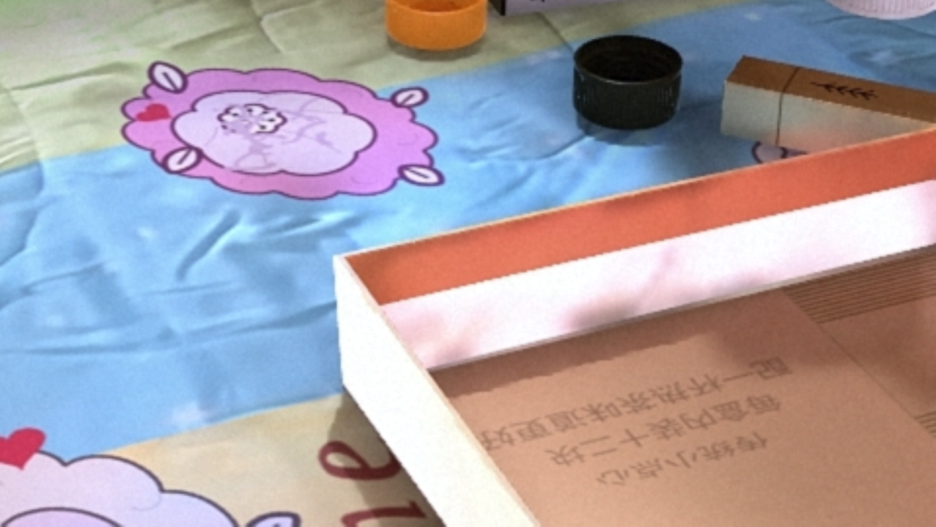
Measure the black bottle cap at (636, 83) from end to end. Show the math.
Actual size ≈ 3.0 cm
Endpoints: (573, 80), (681, 86)
Apparent size = √((681 − 573)² + (86 − 80)²) = 108 px
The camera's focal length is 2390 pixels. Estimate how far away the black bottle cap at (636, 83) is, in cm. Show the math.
Depth = focal length × actual size / apparent size = 2390 × 3.0 / 108 = 66.4 cm
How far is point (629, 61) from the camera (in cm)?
68.6
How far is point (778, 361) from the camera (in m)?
0.560
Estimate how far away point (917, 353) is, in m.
0.562
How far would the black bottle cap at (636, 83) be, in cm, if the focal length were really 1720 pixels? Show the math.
Depth = focal length × actual size / apparent size = 1720 × 3.0 / 108 = 47.8 cm
